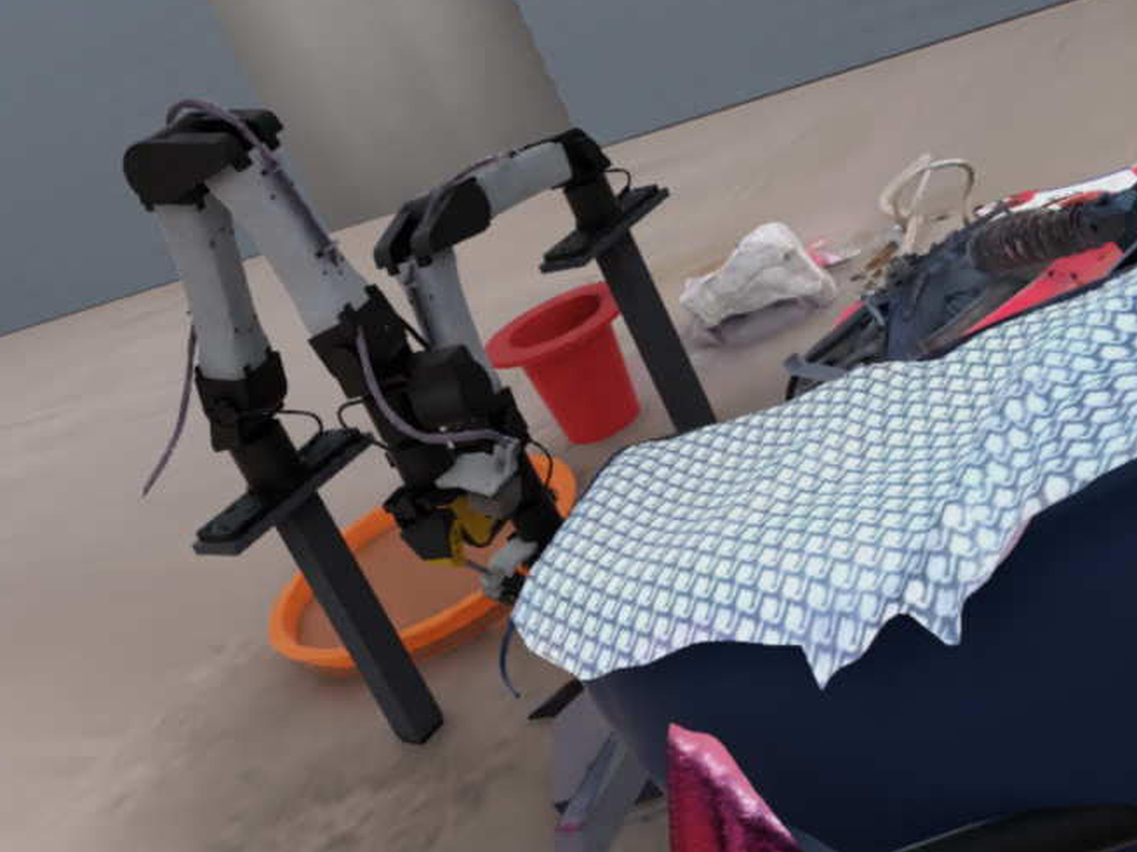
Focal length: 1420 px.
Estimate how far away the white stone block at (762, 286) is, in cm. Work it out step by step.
True size ≈ 20.9 cm
Opposite edges: (702, 331), (807, 254)
Size in the image = √((807 - 702)² + (331 - 254)²) = 130 px
Depth = focal length · true size / size in the image = 1420 · 20.9 / 130 = 228.3 cm
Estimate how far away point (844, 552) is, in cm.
83.7
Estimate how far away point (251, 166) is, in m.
1.311
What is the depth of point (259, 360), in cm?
145.5
